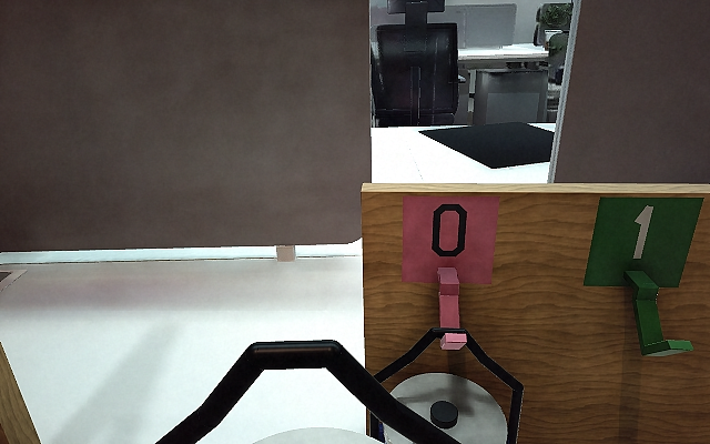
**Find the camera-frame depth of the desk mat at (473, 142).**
about 102.3 cm

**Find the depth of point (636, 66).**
about 46.3 cm

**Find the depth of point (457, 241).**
about 20.4 cm

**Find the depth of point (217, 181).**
about 51.0 cm

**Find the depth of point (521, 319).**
about 21.7 cm

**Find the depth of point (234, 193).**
about 51.6 cm

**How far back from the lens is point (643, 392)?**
about 22.8 cm

